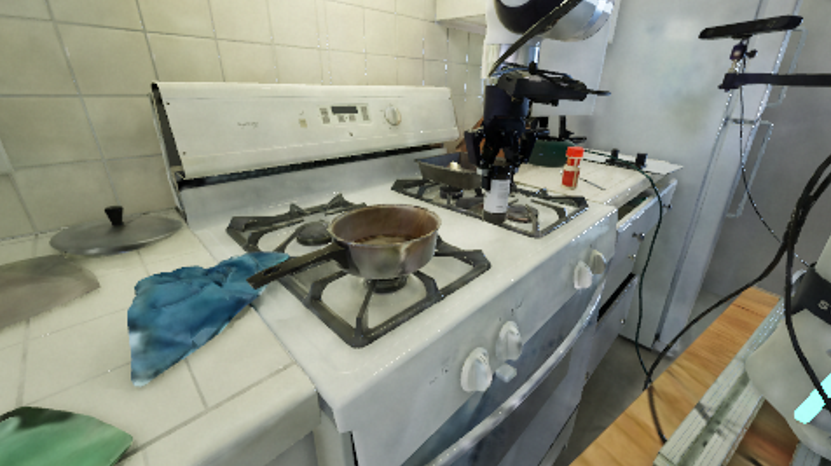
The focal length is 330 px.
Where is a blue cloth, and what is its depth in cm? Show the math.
Position in the image: (192, 294)
Edges: (129, 341), (262, 251)
Apparent size = sqrt((262 - 129)^2 + (341 - 251)^2) = 161 px
Real size ≈ 19.1 cm
Distance = focal length * real size / apparent size = 330 * 19.1 / 161 = 39.1 cm
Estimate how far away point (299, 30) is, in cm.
78.6
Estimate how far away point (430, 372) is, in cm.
37.9
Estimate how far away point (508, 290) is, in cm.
49.0
